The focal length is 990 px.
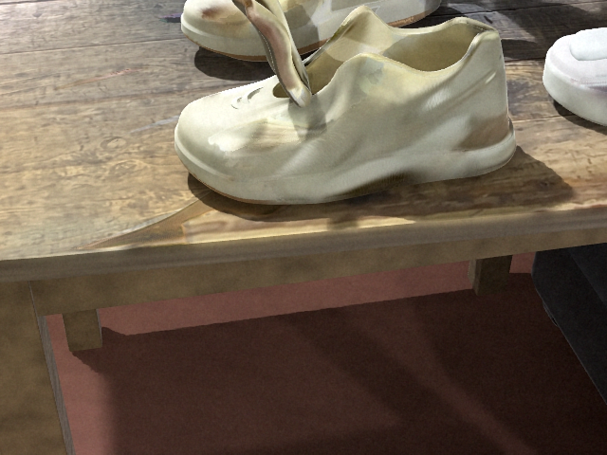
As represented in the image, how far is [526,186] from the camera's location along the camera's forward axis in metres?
0.82

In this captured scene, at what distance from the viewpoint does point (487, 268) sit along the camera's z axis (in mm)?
1937

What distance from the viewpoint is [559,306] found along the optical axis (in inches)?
68.76

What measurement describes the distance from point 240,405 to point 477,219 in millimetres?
1051

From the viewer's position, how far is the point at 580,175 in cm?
83.6

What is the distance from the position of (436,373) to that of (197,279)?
103.7 centimetres

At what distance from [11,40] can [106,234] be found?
1.104 ft

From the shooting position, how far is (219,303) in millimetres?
1958

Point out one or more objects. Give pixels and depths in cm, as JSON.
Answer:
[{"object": "beige sneaker", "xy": [355, 144], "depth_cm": 78.6}]

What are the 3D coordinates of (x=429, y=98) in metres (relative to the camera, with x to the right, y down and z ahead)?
(0.099, -0.102, 0.779)

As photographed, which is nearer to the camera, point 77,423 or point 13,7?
point 13,7

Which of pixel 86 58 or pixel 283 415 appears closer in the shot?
pixel 86 58

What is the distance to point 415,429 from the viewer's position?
1.72 meters

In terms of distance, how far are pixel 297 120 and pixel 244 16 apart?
0.20 m

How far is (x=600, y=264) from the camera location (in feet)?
5.45

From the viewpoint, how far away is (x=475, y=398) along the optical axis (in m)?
1.78

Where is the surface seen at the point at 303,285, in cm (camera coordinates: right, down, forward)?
(-0.1, 11.8, 200.1)

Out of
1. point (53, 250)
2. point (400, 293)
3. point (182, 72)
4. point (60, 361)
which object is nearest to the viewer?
point (53, 250)
